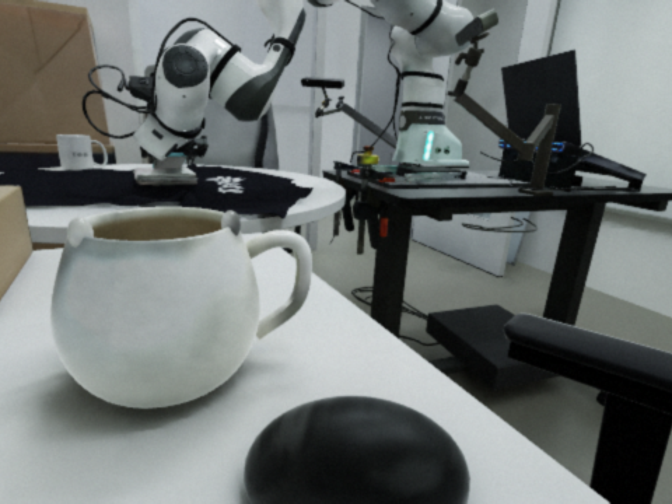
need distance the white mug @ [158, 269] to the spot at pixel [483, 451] 192 mm.
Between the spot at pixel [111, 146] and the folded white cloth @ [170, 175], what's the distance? 1213 mm.
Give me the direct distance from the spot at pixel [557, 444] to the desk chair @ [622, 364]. 1009 mm.
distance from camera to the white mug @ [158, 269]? 192 mm.
